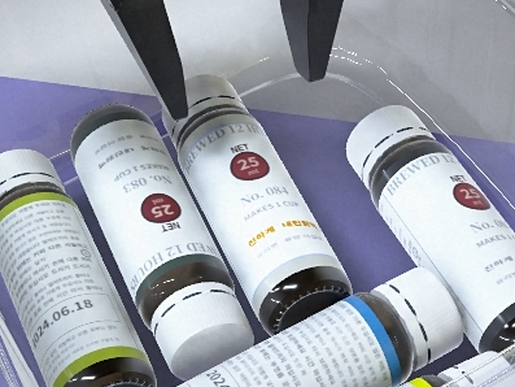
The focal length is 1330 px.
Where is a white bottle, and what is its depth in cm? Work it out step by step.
Position in the image: (282, 225)
Opposite edges: (216, 236), (300, 193)
Apparent size = sqrt((300 - 216)**2 + (236 - 193)**2) = 94 px
Actual size ~ 2.3 cm
Depth = focal length * actual size / apparent size = 1330 * 2.3 / 94 = 32.5 cm
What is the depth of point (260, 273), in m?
0.316
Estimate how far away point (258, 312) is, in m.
0.317
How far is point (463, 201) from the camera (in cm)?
32.2
